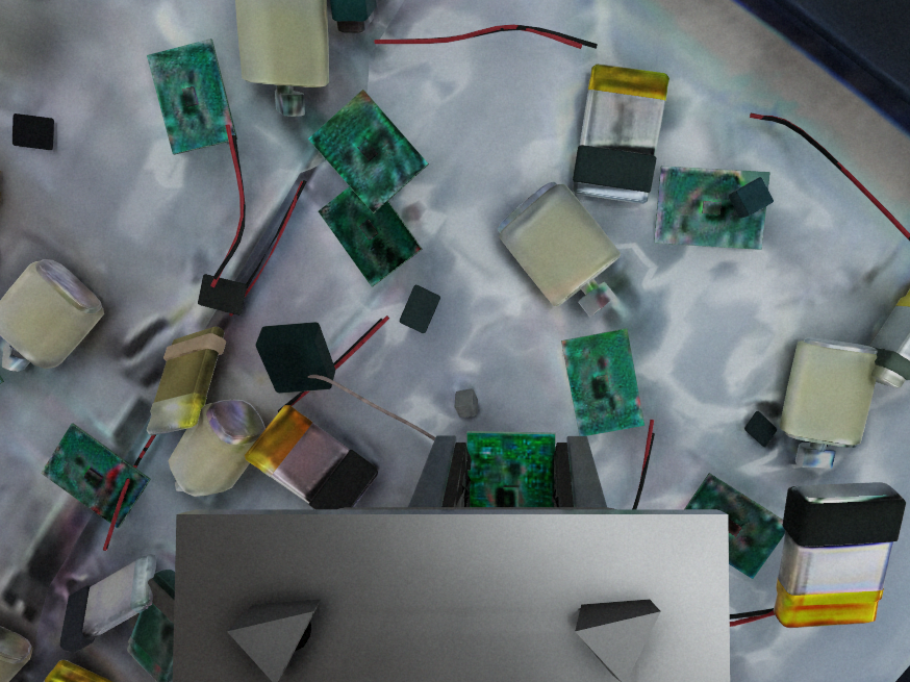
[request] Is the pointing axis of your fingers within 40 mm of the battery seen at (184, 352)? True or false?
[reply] False
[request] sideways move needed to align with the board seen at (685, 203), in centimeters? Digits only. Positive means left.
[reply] -4.3
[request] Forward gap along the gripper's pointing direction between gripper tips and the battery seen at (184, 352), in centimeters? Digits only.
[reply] 5.2
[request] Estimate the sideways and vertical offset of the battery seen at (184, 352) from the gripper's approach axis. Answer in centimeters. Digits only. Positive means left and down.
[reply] [8.6, -1.2]
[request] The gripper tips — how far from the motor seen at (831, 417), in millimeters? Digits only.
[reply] 85
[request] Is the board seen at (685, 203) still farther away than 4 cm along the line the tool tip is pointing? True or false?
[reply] True
